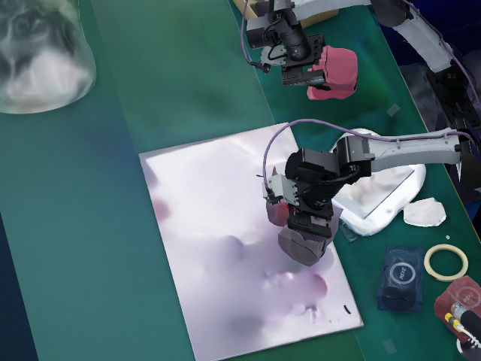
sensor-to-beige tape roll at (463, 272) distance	2.89 meters.
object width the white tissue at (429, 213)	0.09 meters.
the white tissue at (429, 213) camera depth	2.98 meters.
